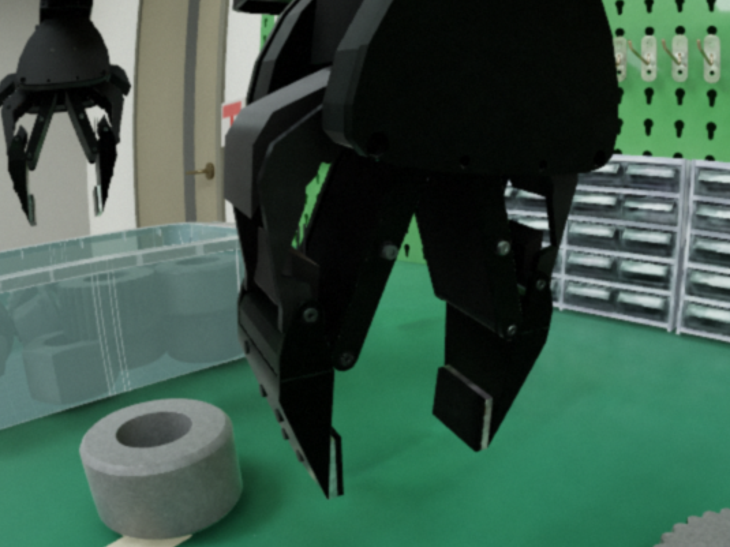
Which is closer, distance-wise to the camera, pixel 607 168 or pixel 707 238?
pixel 707 238

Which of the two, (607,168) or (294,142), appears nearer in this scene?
(294,142)

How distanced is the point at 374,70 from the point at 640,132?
790mm

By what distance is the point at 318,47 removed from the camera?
0.136m

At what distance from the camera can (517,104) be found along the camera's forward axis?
109 millimetres

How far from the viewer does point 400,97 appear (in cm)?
9.6

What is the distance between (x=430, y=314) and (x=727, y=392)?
0.402 meters

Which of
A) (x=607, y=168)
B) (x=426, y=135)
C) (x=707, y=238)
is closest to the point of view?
(x=426, y=135)

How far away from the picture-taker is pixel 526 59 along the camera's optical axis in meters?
0.106

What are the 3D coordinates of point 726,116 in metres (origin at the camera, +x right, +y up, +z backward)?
(0.501, 0.241, -0.635)

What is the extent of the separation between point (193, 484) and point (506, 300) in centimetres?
21.6

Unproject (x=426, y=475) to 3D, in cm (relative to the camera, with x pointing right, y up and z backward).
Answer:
(3.8, -13.3, -34.1)

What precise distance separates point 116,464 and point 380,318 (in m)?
0.487

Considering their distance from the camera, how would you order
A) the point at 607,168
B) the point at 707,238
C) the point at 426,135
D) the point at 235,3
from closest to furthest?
the point at 426,135, the point at 235,3, the point at 707,238, the point at 607,168

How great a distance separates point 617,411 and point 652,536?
0.176m

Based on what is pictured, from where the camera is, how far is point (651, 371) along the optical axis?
0.489 m

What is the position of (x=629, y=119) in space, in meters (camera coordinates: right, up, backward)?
(0.397, 0.249, -0.750)

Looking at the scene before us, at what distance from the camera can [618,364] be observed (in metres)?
0.514

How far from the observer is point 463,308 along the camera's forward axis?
17.0 centimetres

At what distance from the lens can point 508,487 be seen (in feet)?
1.044

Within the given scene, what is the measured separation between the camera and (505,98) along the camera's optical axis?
107 millimetres

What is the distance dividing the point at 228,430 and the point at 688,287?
1.813ft
